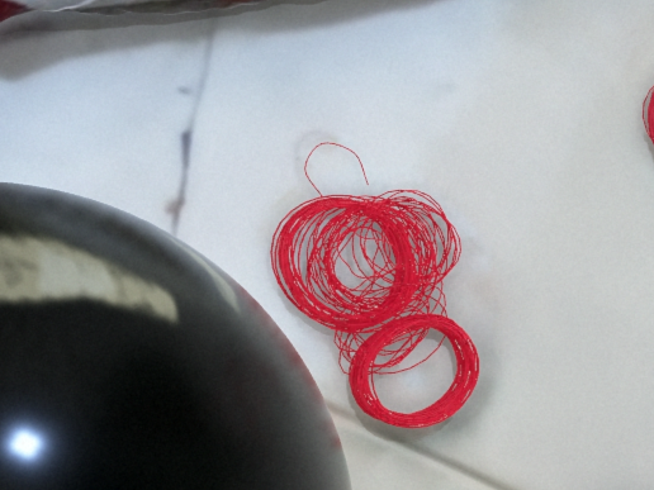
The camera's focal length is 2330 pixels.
**Question:** Point (232, 429) — depth?
**Answer:** Approx. 25.5 inches

**Question:** Find the depth of point (13, 479).
**Answer:** Approx. 24.0 inches

**Question:** Tell me the distance from the camera to point (23, 271).
**Answer:** Approx. 25.4 inches

**Question:** What distance is point (170, 480) from the camera at?
**Answer:** Approx. 24.7 inches

**Question:** Please compute the straight-line distance between point (143, 307) and point (13, 479).
**Answer:** Approx. 2.7 inches

